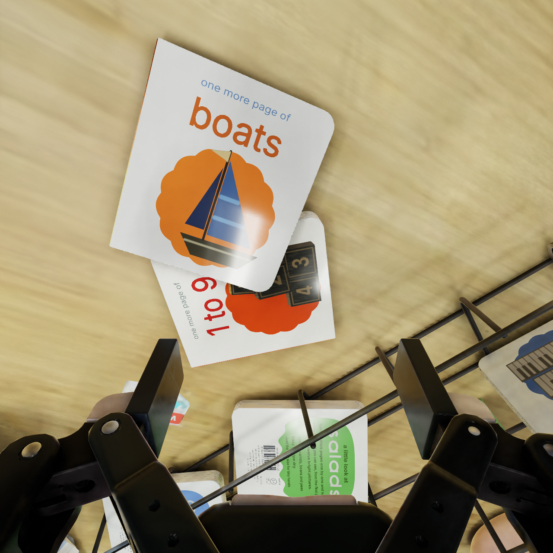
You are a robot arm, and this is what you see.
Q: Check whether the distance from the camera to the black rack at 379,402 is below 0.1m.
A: no
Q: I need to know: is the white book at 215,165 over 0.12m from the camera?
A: yes
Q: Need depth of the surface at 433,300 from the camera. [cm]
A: It's 25.4cm away.
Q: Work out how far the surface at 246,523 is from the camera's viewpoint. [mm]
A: Maybe 80mm.
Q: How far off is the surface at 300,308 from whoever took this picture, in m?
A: 0.228m, roughly.
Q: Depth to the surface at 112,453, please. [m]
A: It's roughly 0.092m from the lens.
